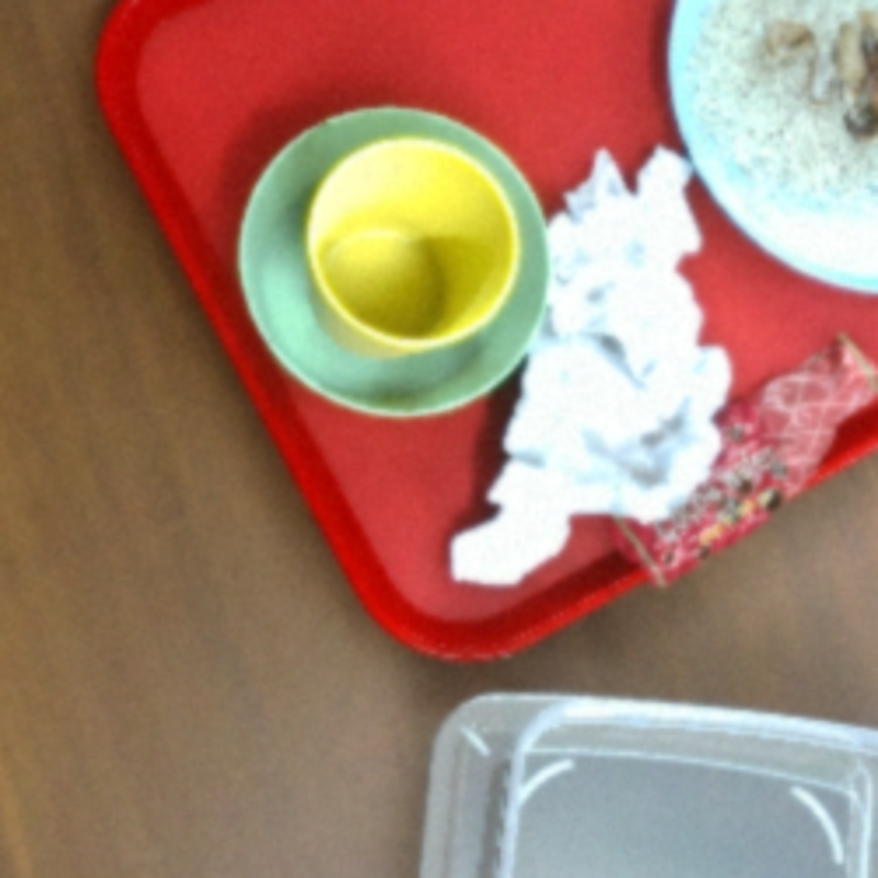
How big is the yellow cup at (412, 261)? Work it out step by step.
Actual span ≈ 8.0 cm
Endpoints: (412, 139), (412, 353)
Span in pixels = 353 − 139 = 214 px
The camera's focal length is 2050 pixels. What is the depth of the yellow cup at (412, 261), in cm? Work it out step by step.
Depth = focal length × actual span ÷ span in pixels = 2050 × 8.0 ÷ 214 = 76.6 cm
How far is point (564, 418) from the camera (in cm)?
80.2
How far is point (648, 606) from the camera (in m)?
0.829
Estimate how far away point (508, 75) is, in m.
0.849
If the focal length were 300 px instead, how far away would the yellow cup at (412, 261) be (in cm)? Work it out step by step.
Depth = focal length × actual span ÷ span in pixels = 300 × 8.0 ÷ 214 = 11.2 cm
